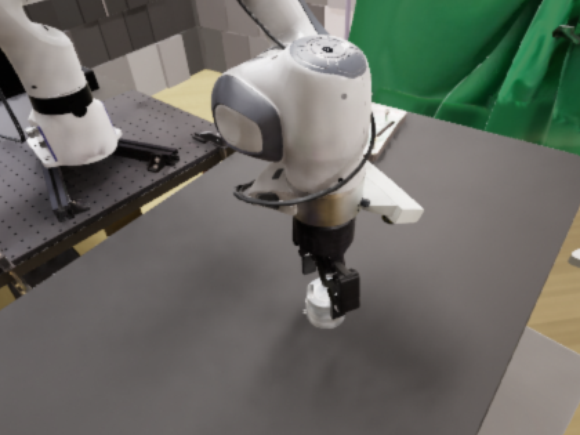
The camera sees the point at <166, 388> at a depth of 55 centimetres.
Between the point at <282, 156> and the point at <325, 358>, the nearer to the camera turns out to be the point at <282, 156>.
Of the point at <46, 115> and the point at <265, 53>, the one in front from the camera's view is the point at <265, 53>.
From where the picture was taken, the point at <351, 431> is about 49 centimetres away.
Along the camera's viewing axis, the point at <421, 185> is 88 centimetres out.
